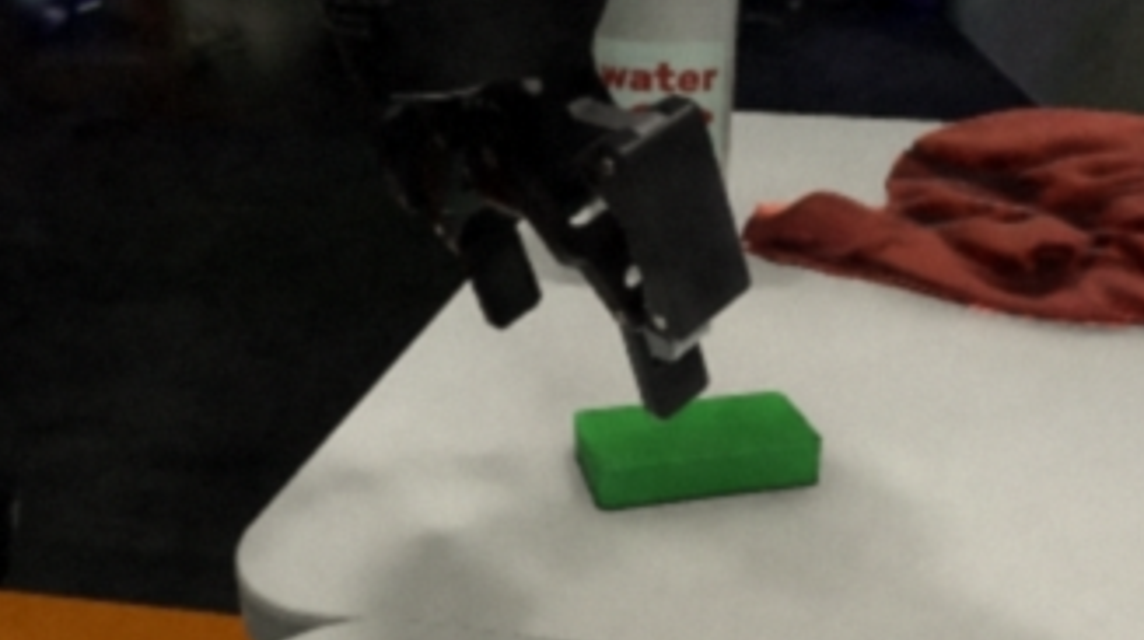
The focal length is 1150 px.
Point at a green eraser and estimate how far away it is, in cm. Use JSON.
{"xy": [641, 459], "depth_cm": 48.8}
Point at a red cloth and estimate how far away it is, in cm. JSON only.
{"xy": [1012, 236], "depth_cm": 77.7}
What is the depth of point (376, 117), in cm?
36.9
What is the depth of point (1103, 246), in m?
0.814
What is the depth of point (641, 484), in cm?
48.7
